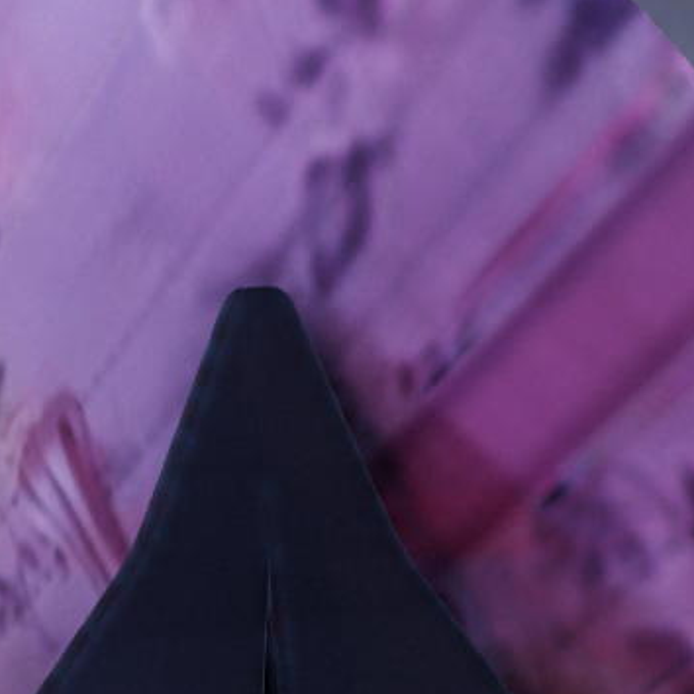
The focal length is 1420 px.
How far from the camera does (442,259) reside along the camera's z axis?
0.108 m

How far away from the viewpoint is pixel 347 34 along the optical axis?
0.370ft

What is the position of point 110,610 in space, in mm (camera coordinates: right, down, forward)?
(-12, 14, 76)

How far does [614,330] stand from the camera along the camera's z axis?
9.9 centimetres

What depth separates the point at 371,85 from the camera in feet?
0.366

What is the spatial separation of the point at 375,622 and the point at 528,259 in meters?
0.036

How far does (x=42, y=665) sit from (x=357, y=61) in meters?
0.077

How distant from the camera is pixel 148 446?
13.6cm

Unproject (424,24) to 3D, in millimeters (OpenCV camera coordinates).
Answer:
(6, -24, 107)

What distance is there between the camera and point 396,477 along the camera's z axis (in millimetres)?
114

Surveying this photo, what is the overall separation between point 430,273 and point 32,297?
5.5cm

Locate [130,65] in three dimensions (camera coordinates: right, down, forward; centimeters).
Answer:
(-2.1, -2.7, 13.3)

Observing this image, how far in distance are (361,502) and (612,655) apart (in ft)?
0.087

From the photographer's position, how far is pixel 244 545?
0.266 ft

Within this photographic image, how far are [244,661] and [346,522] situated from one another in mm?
13

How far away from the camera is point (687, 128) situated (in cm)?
9.3

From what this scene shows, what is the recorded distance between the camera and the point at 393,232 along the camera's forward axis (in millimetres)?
112

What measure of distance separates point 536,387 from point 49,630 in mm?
71
